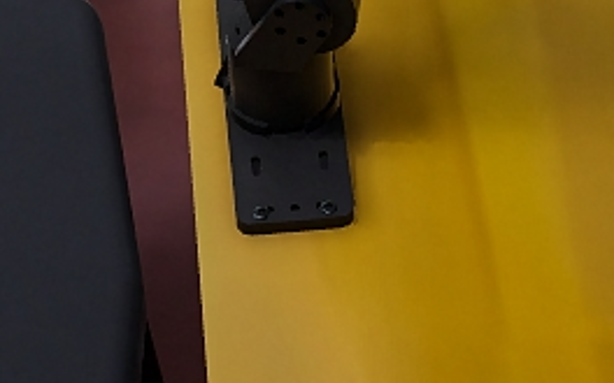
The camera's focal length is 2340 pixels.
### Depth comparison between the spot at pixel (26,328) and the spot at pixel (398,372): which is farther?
the spot at pixel (26,328)

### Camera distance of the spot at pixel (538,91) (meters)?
1.42 m

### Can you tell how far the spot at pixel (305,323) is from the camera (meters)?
1.31 m

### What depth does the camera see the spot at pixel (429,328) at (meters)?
1.30 m

